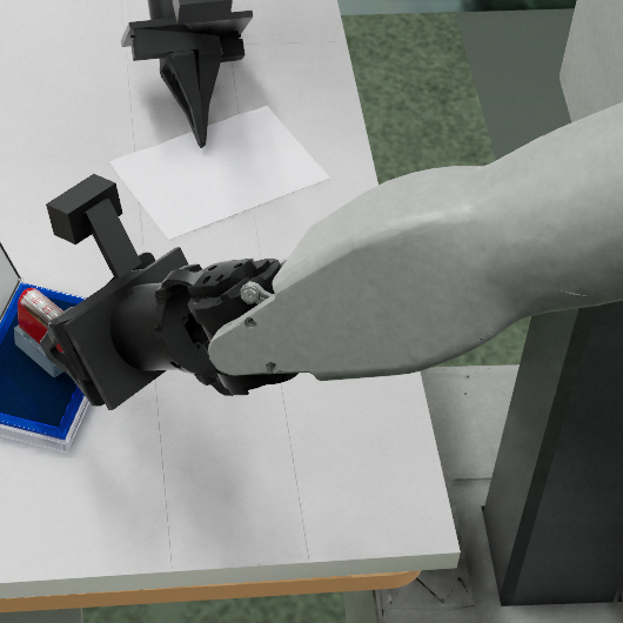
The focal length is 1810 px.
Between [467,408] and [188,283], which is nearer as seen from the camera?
[188,283]

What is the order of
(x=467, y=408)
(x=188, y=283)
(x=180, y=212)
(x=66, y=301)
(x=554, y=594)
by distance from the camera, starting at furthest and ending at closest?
1. (x=467, y=408)
2. (x=554, y=594)
3. (x=180, y=212)
4. (x=66, y=301)
5. (x=188, y=283)

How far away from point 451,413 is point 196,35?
62.4cm

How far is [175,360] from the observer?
1.129 metres

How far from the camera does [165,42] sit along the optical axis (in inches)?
57.95

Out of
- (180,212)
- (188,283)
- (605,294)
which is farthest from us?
(180,212)

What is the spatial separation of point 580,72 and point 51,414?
0.482m

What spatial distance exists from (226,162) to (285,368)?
1.558ft

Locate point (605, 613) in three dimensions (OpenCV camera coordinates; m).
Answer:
(0.290, 0.297, 1.793)

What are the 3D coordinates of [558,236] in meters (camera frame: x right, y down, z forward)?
(0.131, -0.040, 0.971)

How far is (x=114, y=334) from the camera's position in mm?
1173

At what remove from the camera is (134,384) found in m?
1.186

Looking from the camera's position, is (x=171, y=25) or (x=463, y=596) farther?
(x=463, y=596)

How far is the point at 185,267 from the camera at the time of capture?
44.55 inches

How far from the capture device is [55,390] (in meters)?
1.303

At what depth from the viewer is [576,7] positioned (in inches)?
55.50

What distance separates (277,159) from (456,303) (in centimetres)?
52.3

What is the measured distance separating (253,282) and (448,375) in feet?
3.121

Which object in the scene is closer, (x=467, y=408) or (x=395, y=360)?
(x=395, y=360)

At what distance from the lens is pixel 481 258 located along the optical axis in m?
0.996

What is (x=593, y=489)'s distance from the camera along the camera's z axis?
165.6 centimetres

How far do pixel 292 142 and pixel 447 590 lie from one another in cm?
52.0

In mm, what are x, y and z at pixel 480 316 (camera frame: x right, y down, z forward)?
(93, 3, 1011)
